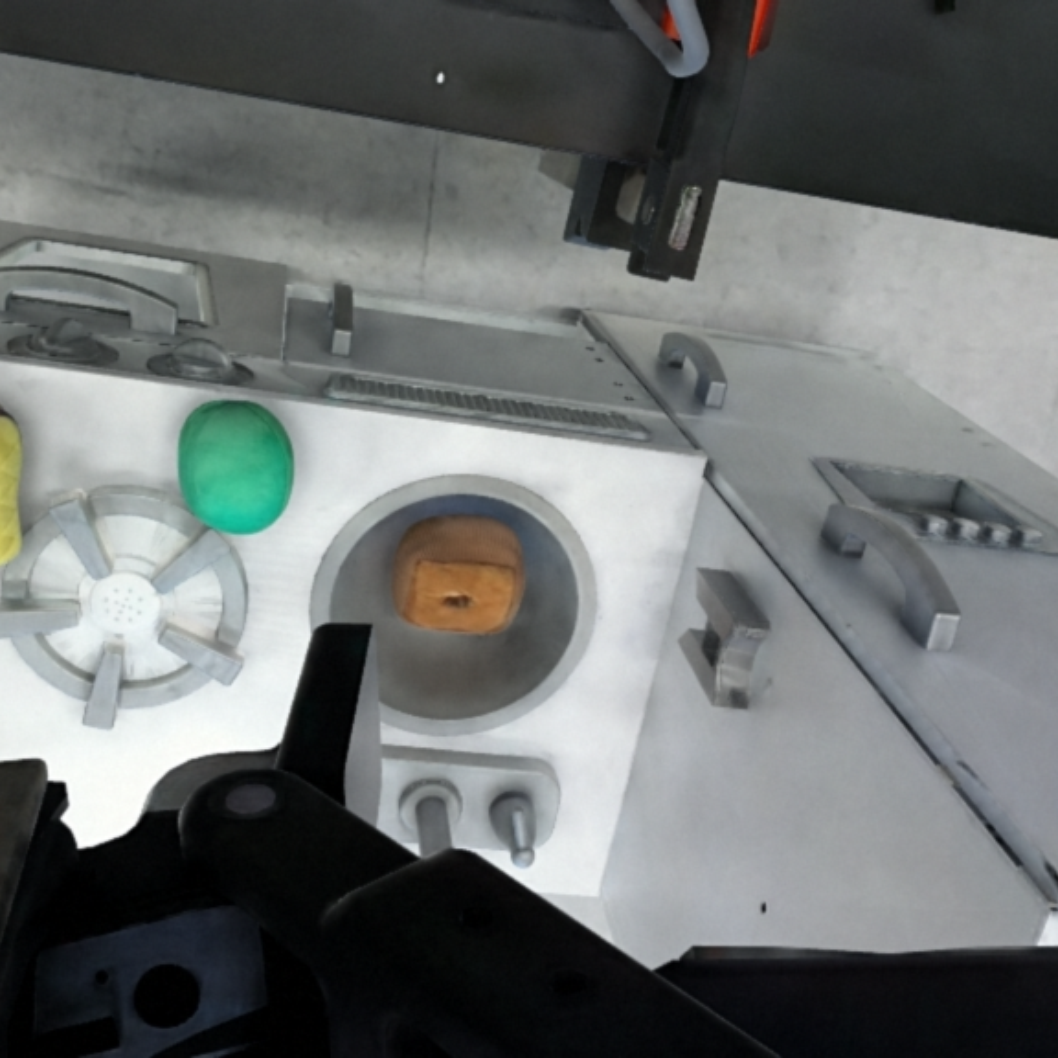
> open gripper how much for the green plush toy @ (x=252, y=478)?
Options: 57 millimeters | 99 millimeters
57 millimeters
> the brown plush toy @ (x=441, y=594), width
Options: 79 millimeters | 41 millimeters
79 millimeters
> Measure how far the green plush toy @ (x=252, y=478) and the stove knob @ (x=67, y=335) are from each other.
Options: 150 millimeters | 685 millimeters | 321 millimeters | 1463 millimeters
150 millimeters
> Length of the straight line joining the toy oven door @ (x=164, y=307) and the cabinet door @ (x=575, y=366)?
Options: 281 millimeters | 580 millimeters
281 millimeters
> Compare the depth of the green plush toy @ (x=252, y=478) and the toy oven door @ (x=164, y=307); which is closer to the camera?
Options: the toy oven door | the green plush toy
the green plush toy
